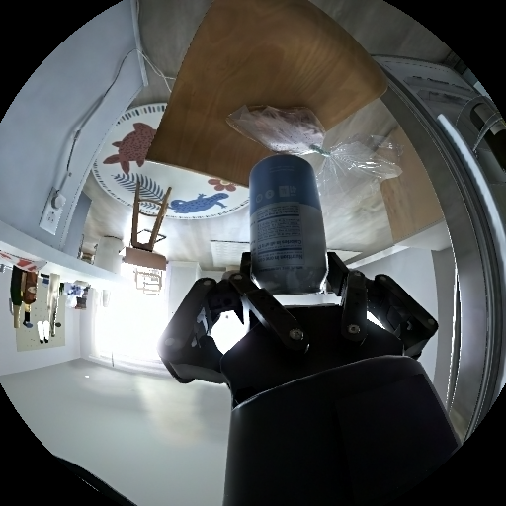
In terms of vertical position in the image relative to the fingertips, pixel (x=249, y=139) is further up.
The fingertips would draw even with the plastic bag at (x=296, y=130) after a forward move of 0.229 m.
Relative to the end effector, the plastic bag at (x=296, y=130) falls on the right.
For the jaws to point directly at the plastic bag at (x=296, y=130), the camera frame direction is up.
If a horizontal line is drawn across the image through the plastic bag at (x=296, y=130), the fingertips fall below it.
